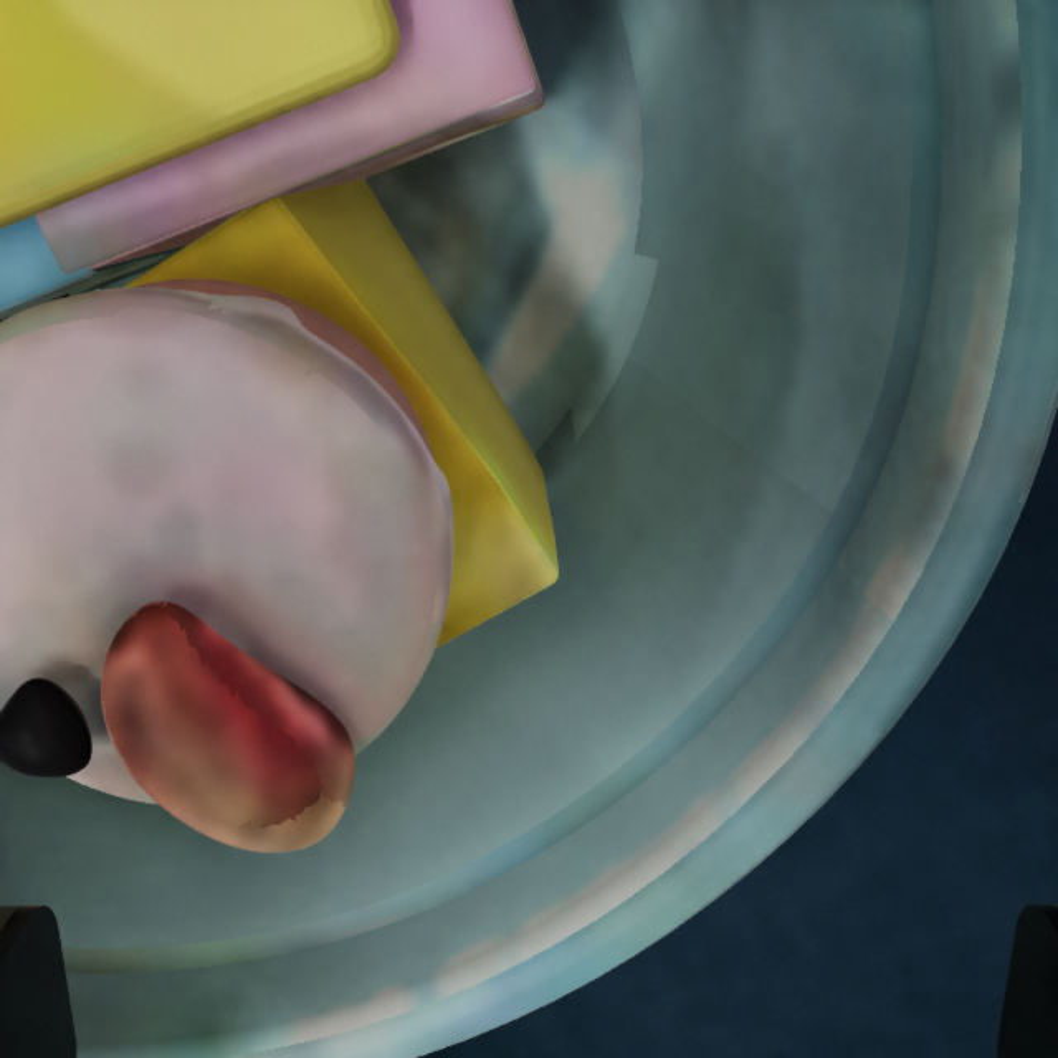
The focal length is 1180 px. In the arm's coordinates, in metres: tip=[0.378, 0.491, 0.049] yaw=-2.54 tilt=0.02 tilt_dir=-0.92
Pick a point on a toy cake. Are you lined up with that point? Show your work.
Toy cake: pixel (204, 678)
Spot straight below the gripper: (533, 566)
Gap right in the image ≈ -0.038 m
Gap up in the image ≈ 0.015 m (as if seen from straight overhead; perspective puts the point's pixel below the landing spot)
Image right, in the arm's axes = (cos(yaw), sin(yaw)) = (cos(-2.54), sin(-2.54)) = (-0.824, -0.566)
Image up, in the arm's axes = (-sin(yaw), cos(yaw)) = (0.566, -0.824)
Move = gap right × image right + gap up × image up = -0.038 × (-0.824, -0.566) + 0.015 × (0.566, -0.824) = (0.040, 0.009) m
New position = tip + move = (0.378, 0.491) + (0.040, 0.009) = (0.418, 0.500) m
Distance to move = √(0.040² + 0.009²) = 0.041 m
Lined up (within 0.02 m)? 0.041 ≥ 0.02, so no
